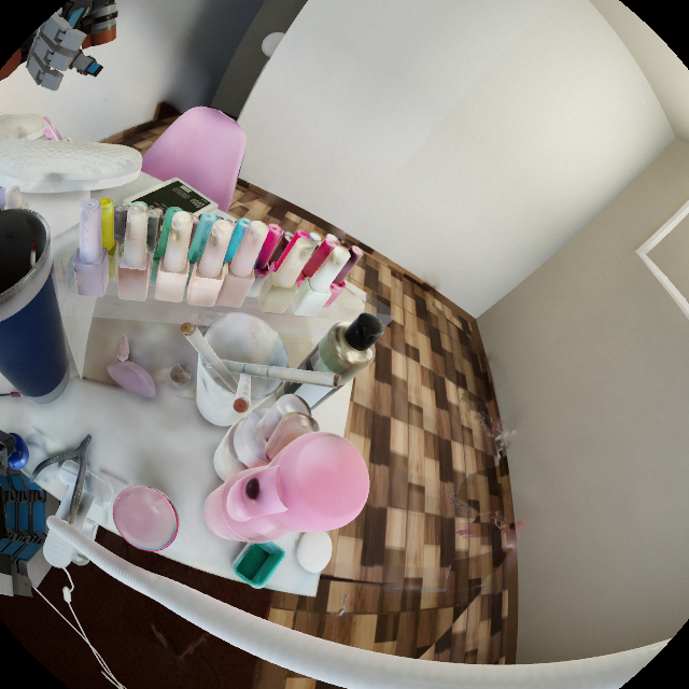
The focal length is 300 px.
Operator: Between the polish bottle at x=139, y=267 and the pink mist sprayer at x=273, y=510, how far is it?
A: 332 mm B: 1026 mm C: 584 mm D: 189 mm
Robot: D
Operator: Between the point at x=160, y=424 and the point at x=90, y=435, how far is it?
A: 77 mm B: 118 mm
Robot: A
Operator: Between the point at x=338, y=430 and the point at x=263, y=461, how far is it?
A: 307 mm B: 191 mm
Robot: B
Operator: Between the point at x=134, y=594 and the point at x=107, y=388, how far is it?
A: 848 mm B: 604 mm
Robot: A
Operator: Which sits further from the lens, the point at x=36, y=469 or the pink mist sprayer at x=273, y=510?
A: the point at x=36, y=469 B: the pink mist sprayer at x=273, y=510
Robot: A
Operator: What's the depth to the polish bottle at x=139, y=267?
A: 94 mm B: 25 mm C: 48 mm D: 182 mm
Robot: D
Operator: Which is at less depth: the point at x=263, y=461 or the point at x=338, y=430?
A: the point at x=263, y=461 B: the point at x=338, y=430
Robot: A
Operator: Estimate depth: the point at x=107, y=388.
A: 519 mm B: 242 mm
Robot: B
